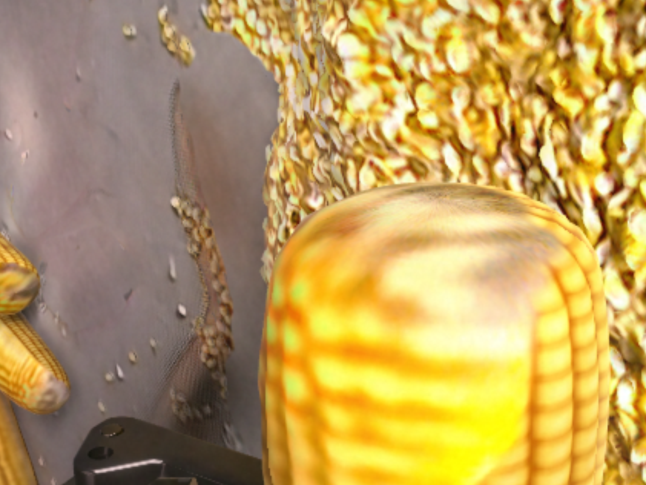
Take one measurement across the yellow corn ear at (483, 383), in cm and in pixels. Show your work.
True span ≈ 5.4 cm
Edge pixels: (257, 383), (609, 383)
Apparent span = 609 − 257 = 352 px
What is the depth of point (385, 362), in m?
0.140
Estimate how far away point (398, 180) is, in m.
0.418
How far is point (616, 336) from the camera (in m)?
0.338
